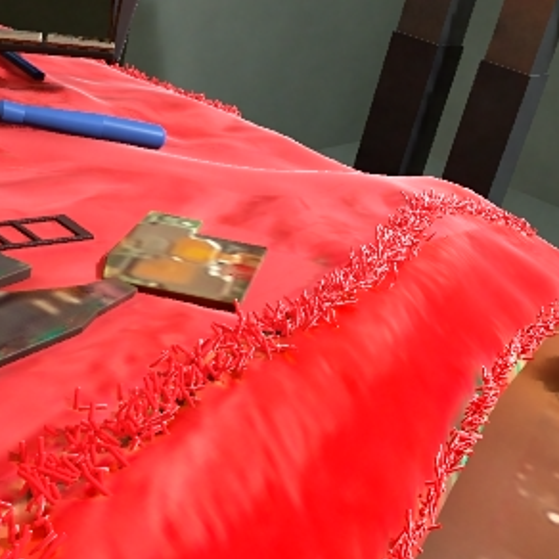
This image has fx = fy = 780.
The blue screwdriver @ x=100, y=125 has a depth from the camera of 334mm.
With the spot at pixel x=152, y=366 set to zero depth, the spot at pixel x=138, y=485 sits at -31mm.
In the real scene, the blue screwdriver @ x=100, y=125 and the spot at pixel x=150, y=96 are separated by 109mm, point to point.
